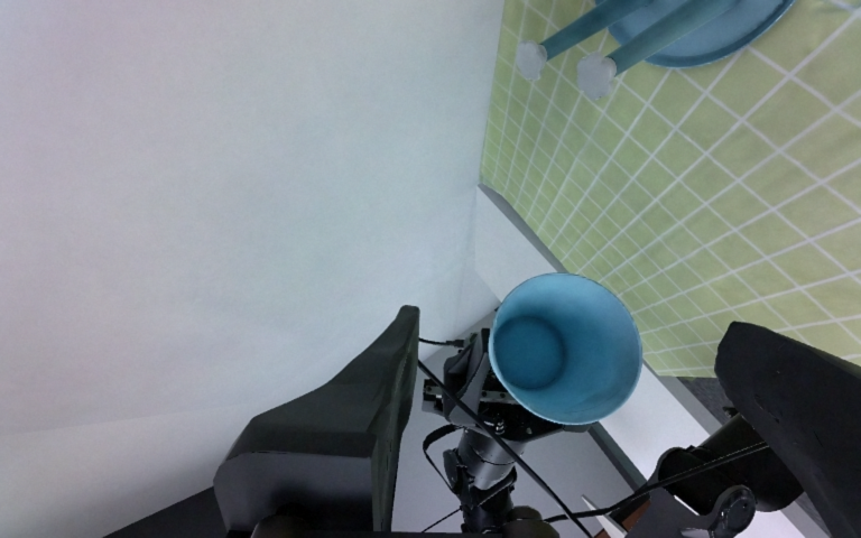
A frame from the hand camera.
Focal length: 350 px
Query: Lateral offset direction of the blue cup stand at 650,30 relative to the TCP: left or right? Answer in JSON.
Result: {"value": "right"}
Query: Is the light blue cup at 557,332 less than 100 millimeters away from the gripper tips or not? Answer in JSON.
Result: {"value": false}
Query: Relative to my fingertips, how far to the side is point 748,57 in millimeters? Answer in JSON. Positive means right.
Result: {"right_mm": 196}
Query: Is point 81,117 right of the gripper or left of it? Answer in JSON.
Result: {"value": "left"}
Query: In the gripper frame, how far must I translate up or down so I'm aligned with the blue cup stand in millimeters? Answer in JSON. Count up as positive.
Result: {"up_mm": 123}
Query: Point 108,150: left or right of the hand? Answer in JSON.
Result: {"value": "left"}
